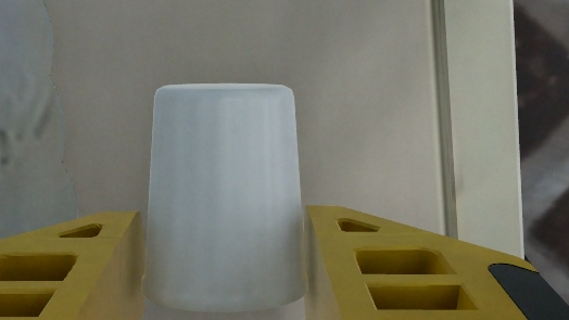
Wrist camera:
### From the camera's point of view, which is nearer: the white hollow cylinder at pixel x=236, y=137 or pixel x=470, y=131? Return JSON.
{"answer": "white hollow cylinder at pixel x=236, y=137"}

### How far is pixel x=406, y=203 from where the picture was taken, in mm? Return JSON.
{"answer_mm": 204}

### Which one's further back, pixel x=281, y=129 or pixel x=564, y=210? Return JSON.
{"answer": "pixel x=564, y=210"}

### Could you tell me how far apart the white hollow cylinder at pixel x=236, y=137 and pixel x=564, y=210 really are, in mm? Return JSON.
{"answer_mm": 820}

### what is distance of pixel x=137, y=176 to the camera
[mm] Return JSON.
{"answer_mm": 203}

